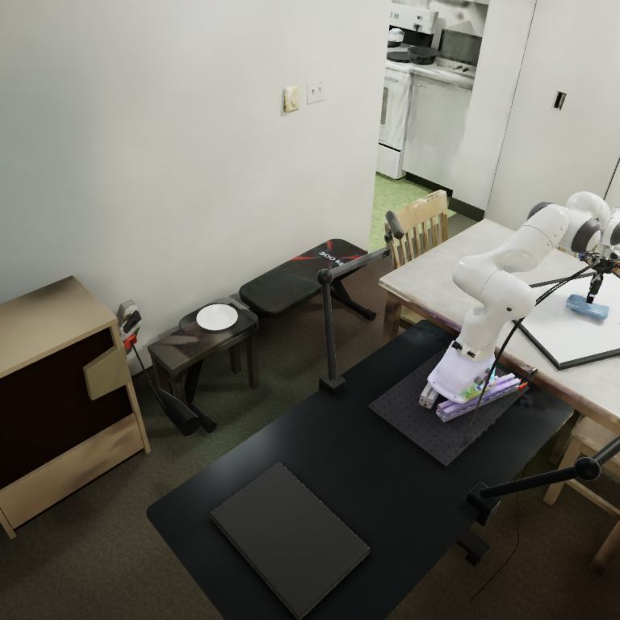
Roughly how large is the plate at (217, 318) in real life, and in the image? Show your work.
Physical size ≈ 18.4 cm
Opposite edges: (196, 317), (237, 317)
Size in pixels = 237 − 196 = 41 px
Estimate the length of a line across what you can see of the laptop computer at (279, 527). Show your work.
Physical size ≈ 35.0 cm
Opposite edges: (242, 488), (335, 586)
Size in pixels = √((335 − 242)² + (586 − 488)²) = 135 px
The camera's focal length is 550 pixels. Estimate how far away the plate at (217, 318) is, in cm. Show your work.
Distance = focal length × physical size ÷ size in pixels = 550 × 18.4 ÷ 41 = 246.8 cm
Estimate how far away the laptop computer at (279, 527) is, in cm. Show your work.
Distance = focal length × physical size ÷ size in pixels = 550 × 35.0 ÷ 135 = 142.6 cm
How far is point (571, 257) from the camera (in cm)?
240.9
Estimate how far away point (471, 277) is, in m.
1.565
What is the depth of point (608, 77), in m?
3.114
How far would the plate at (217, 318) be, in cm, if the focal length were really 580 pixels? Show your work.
Distance = focal length × physical size ÷ size in pixels = 580 × 18.4 ÷ 41 = 260.3 cm
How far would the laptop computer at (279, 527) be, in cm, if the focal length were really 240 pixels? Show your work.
Distance = focal length × physical size ÷ size in pixels = 240 × 35.0 ÷ 135 = 62.2 cm
